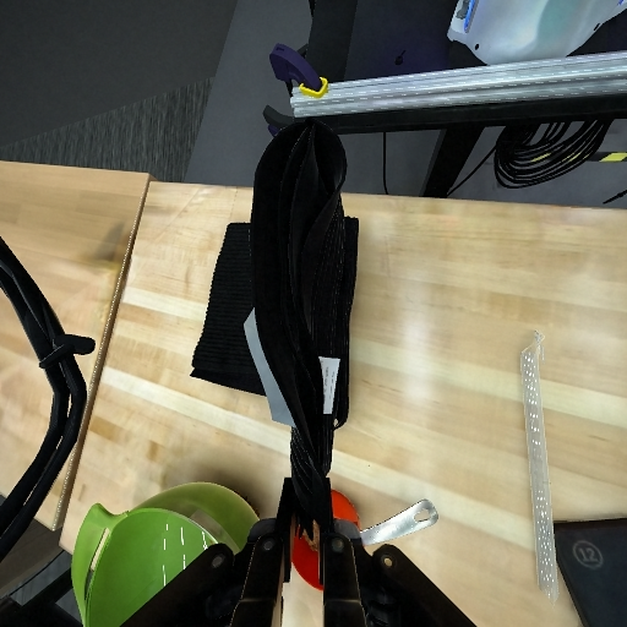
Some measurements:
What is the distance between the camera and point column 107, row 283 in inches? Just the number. 14.3
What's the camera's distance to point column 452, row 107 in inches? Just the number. 11.8
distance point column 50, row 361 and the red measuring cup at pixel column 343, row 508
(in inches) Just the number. 10.6
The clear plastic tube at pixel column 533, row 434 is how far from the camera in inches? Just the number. 8.0
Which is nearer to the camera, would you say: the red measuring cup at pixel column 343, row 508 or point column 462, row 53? red measuring cup at pixel column 343, row 508
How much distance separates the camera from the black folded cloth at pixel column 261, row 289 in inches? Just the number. 3.9
